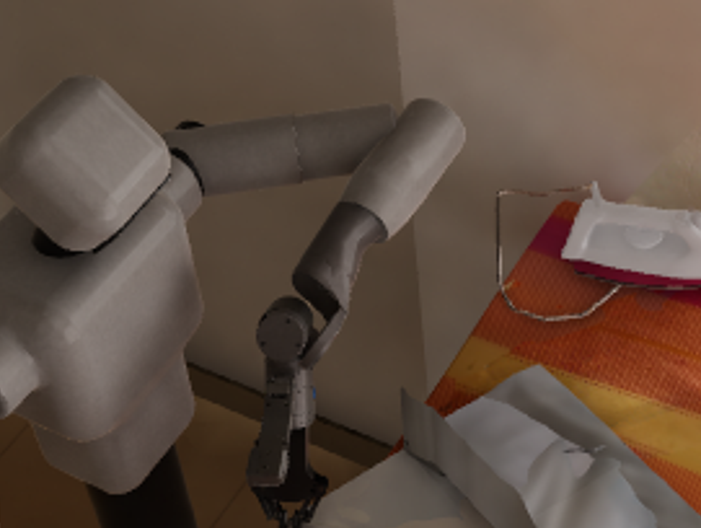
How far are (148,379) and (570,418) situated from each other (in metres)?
0.526

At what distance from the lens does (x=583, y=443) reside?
1928 millimetres

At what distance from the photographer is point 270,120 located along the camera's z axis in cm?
193.9

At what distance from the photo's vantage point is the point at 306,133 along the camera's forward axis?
75.74 inches

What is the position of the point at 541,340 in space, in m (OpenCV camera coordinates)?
(0.256, 0.102, 2.071)

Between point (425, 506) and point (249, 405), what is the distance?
4.520 ft

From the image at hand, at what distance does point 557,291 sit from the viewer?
6.989ft

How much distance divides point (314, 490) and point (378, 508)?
10.0cm

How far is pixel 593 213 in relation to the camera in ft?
6.892

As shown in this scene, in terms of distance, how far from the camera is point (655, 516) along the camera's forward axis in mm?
1849

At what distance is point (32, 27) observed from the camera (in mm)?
2760

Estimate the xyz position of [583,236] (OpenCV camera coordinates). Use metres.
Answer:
(0.318, -0.037, 2.112)

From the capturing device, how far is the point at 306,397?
1.813 metres

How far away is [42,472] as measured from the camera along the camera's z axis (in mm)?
3230

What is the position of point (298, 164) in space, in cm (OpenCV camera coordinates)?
(-6.4, -12.3, 192.4)
